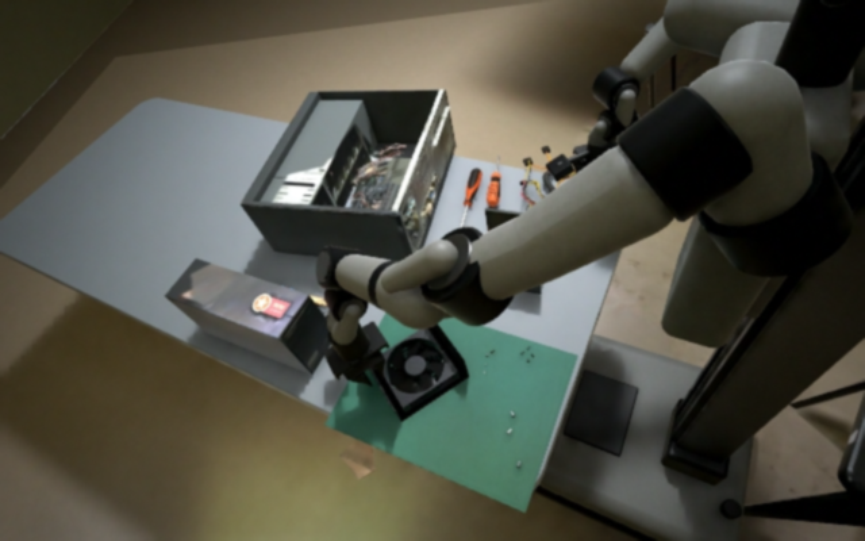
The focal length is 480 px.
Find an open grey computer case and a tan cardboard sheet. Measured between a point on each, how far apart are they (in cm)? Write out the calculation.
Open grey computer case: pixel (346, 144), depth ≈ 117.2 cm
Tan cardboard sheet: pixel (360, 449), depth ≈ 90.5 cm
Gap in the image plane ≈ 65.1 cm
Depth gap = 117.2 - 90.5 = 26.7 cm
Distance = √(gap in the image plane² + depth gap²) = √(65.1² + 26.7²) = 70.4 cm
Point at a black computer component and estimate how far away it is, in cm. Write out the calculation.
Position in the image: (406, 392)
Opposite edges: (383, 393), (453, 346)
Apparent span = √((453 - 383)² + (393 - 346)²) = 84 px
True span ≈ 16.4 cm
Distance = focal length · true span / apparent span = 480 · 16.4 / 84 = 93.7 cm
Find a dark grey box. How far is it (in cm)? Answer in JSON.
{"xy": [276, 314], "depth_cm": 87.9}
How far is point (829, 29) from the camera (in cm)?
39.3
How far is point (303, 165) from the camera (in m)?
1.117
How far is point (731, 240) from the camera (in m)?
0.393
